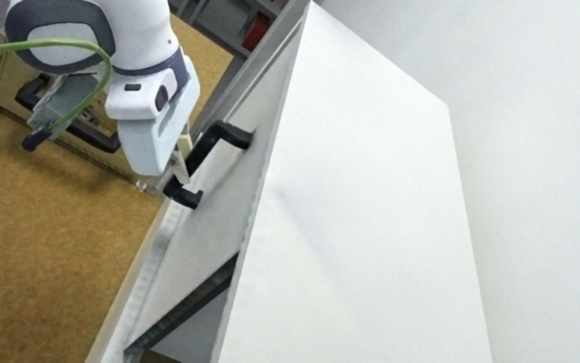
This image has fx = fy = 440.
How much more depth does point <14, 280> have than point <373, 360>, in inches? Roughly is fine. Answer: 17in.
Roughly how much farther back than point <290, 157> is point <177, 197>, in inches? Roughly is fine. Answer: 9in.
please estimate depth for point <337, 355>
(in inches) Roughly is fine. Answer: 15in.
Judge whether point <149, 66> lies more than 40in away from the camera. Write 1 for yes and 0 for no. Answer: 0
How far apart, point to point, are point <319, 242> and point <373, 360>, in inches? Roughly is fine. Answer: 5in.
